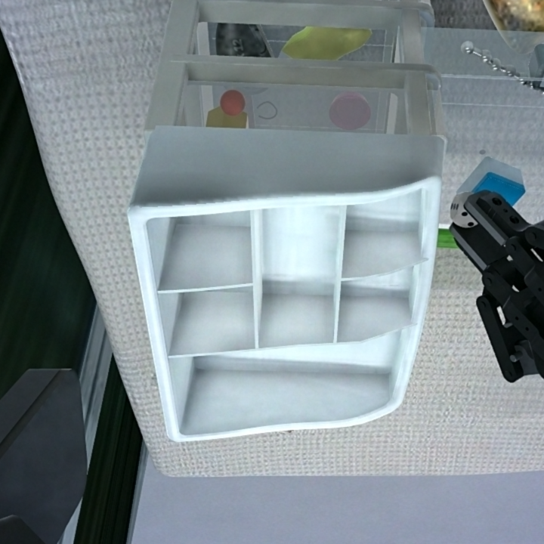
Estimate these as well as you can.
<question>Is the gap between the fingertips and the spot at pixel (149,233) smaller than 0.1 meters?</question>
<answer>No.</answer>
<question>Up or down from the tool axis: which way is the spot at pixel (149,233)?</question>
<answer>Down.</answer>
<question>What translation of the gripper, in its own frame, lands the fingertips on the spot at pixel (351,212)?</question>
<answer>Right by 0.003 meters, then down by 0.041 meters, then forward by 0.353 meters.</answer>
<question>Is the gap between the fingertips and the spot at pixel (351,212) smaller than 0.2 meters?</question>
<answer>No.</answer>
